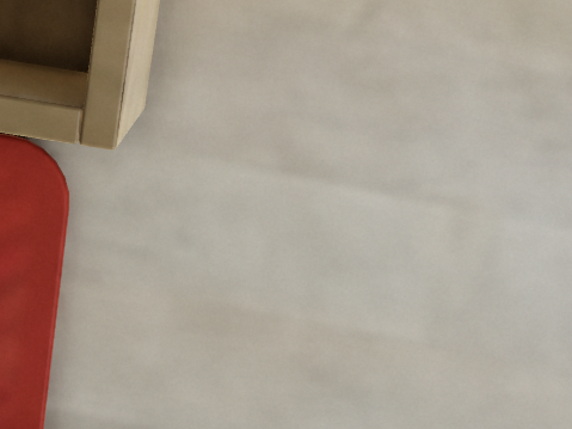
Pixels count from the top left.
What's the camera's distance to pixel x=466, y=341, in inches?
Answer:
11.0 in
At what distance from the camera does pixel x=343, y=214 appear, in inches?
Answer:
10.7 in
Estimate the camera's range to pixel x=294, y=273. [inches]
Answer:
10.9 in
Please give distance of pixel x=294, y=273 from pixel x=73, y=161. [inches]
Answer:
2.2 in
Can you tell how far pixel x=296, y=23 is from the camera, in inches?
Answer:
10.3 in
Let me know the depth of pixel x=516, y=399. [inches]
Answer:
11.1 in
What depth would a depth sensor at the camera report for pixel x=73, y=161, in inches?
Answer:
10.6 in
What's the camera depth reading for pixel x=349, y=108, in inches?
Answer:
10.5 in
